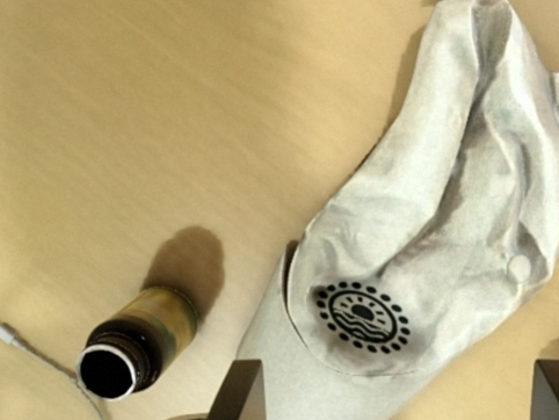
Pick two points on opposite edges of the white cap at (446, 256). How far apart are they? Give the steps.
Real span ≈ 12.6 cm
Endpoints: (336, 193), (526, 302)
Span in pixels = √((526 − 336)² + (302 − 193)²) = 219 px
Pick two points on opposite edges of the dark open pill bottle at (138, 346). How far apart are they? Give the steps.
Real span ≈ 4.6 cm
Endpoints: (108, 316), (163, 372)
Span in pixels = √((163 − 108)² + (372 − 316)²) = 78 px
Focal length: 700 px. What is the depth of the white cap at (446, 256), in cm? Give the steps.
Depth = focal length × real span / span in pixels = 700 × 12.6 / 219 = 40.3 cm
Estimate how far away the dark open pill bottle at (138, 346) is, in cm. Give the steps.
Depth = focal length × real span / span in pixels = 700 × 4.6 / 78 = 41.3 cm
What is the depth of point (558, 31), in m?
0.387
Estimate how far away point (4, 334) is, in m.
0.484
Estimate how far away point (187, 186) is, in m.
0.440
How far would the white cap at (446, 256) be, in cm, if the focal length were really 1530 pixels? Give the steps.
Depth = focal length × real span / span in pixels = 1530 × 12.6 / 219 = 88.0 cm
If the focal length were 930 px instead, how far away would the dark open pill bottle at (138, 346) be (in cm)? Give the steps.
Depth = focal length × real span / span in pixels = 930 × 4.6 / 78 = 54.8 cm
